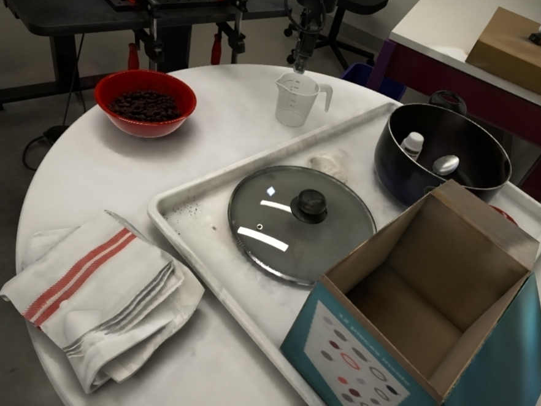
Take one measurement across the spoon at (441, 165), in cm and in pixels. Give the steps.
Real span ≈ 5.0 cm
Opposite edges: (433, 165), (457, 165)
Span in the image = 457 - 433 = 24 px
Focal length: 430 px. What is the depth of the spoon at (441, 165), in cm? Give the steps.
Depth = focal length · real span / span in the image = 430 · 5.0 / 24 = 89.6 cm
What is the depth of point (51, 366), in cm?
46.0
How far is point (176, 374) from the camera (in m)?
0.488
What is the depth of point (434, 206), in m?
0.592
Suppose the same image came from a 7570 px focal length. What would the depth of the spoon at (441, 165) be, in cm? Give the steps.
Depth = focal length · real span / span in the image = 7570 · 5.0 / 24 = 1577.1 cm
